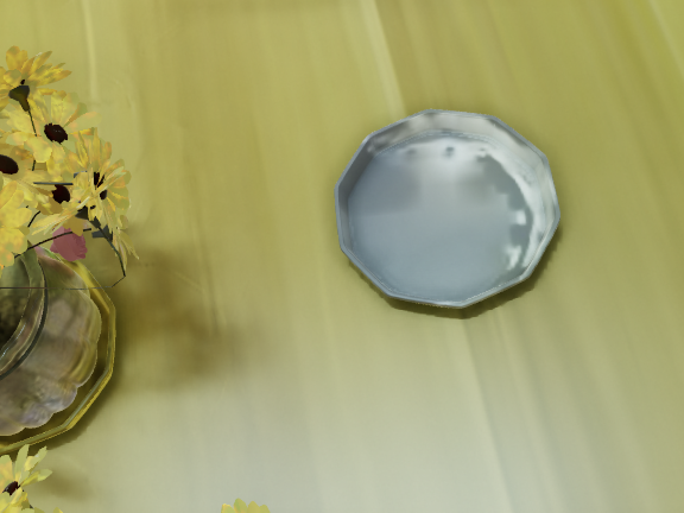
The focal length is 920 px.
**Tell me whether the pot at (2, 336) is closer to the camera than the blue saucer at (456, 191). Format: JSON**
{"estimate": true}

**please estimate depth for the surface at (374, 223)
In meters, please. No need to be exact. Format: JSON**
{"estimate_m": 0.48}

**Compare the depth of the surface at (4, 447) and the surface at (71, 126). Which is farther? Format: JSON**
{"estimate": "surface at (4, 447)"}

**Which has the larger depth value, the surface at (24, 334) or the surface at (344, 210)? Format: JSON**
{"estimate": "surface at (344, 210)"}

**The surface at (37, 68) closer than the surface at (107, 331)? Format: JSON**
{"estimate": true}

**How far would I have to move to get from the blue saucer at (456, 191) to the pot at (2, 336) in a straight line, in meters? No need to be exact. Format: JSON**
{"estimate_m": 0.23}

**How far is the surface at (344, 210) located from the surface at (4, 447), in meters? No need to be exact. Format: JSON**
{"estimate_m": 0.20}

